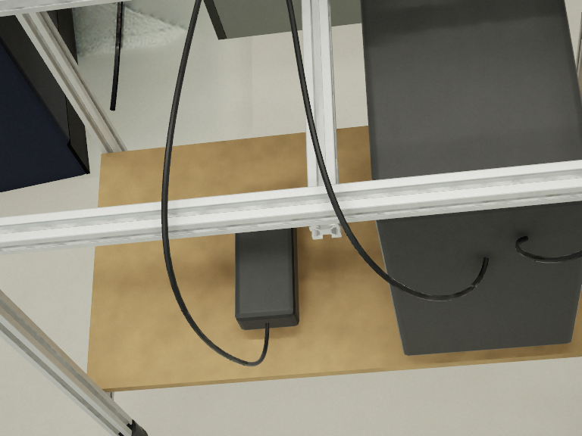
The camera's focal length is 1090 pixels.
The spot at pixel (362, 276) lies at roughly 1.103 m from the camera.
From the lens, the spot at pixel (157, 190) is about 1.189 m away.
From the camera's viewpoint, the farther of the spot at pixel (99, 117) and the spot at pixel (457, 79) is the spot at pixel (99, 117).
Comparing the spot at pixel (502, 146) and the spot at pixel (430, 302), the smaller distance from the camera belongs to the spot at pixel (502, 146).
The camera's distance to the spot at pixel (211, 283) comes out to 1.127 m.
